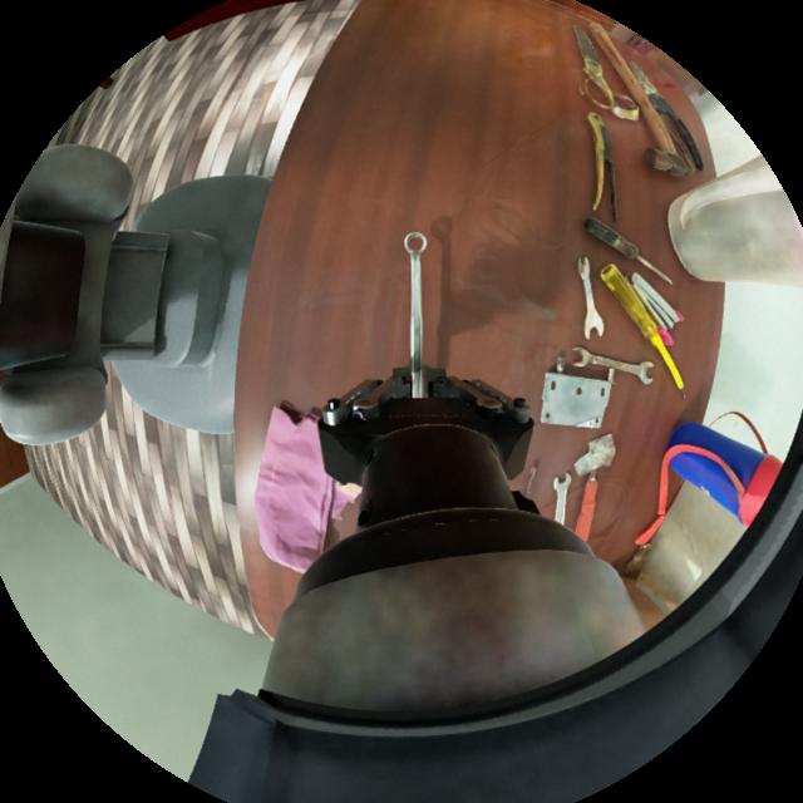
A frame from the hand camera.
(1) In the left-right direction, how far is the open end wrench at (591, 321) from the fingers in centimeters?
Solution: right: 18.0
(2) What's the approach distance from the fingertips to the open end wrench at (591, 321) in centimeters? Leave out the unit.
Solution: 4.0
(3) vertical offset, wrist-cam image, gripper line to the open end wrench at (591, 321)
Give it in centimeters.
Solution: up: 4.0
